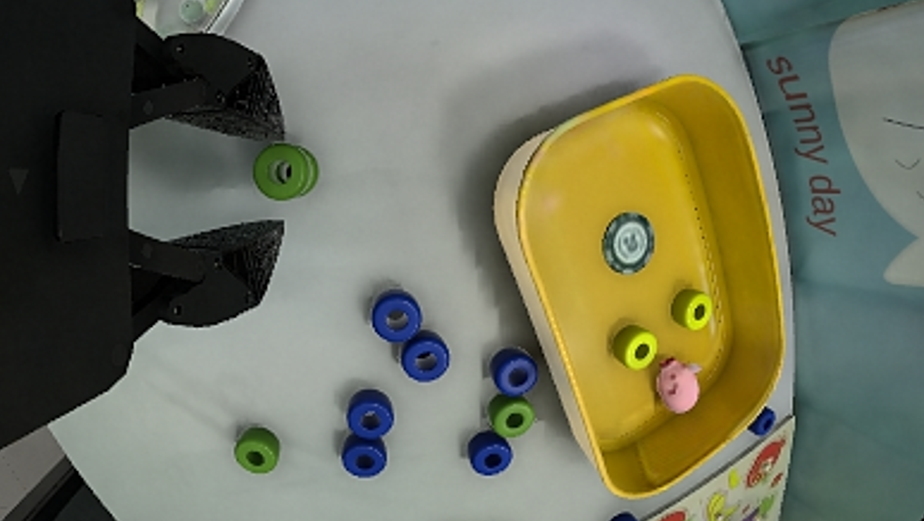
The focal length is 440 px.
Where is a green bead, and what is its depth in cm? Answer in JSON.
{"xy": [268, 450], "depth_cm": 22.1}
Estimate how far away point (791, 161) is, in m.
0.280
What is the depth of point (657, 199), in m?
0.268
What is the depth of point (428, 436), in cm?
25.5
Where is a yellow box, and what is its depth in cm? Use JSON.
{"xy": [703, 242], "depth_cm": 27.6}
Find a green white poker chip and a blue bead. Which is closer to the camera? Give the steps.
Green white poker chip: at (621, 244), depth: about 26.1 cm
Blue bead: at (380, 309), depth: about 22.7 cm
Depths: 22.7 < 26.1
Answer: blue bead
